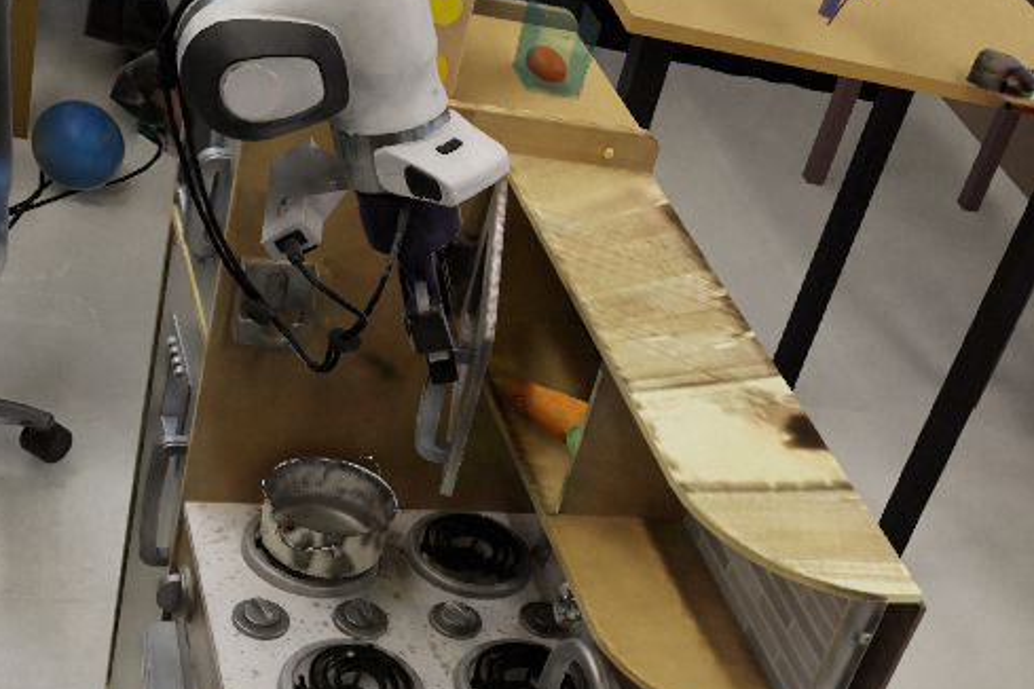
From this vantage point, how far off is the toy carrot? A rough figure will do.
1.5 meters
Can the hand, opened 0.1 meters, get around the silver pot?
no
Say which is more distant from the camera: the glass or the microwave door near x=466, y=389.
the glass
